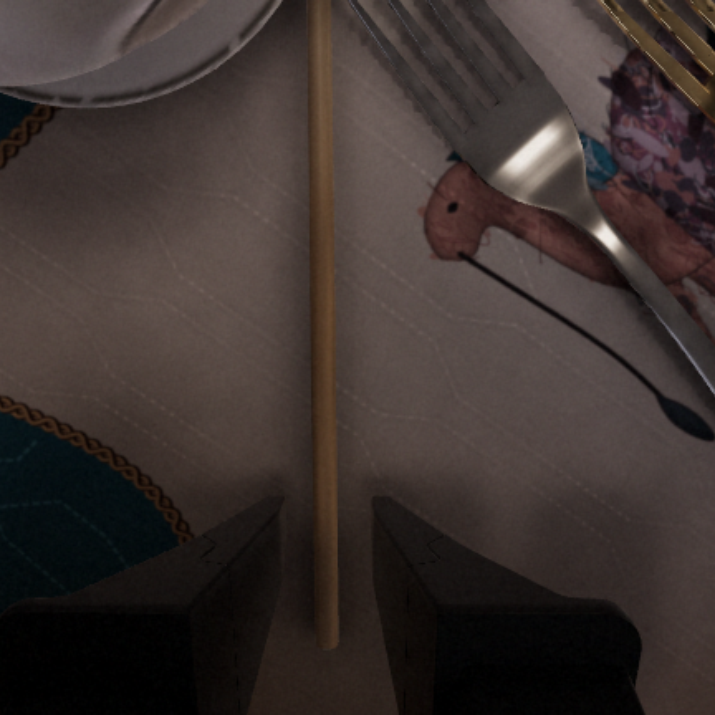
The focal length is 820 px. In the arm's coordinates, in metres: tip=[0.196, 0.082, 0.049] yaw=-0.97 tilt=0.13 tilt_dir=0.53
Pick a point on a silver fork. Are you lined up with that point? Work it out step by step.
Silver fork: at (538, 172)
Where the gripper would land: (330, 466)
Offset right in the image: about 0.050 m
Offset up in the image: about 0.075 m
Image right, in the arm's axes = (cos(yaw), sin(yaw)) = (cos(-0.97), sin(-0.97)) = (0.565, -0.825)
Image up, in the arm's axes = (-sin(yaw), cos(yaw)) = (0.825, 0.565)
Move = offset right * image right + offset up * image up = 0.050 * (0.565, -0.825) + 0.075 * (0.825, 0.565) = (0.090, 0.001) m
Goal = tip + move = (0.196, 0.082) + (0.090, 0.001) = (0.286, 0.083) m
Distance to move = sqrt(0.090^2 + 0.001^2) = 0.090 m
Lined up (within 0.02 m)? 0.090 >= 0.02, so no
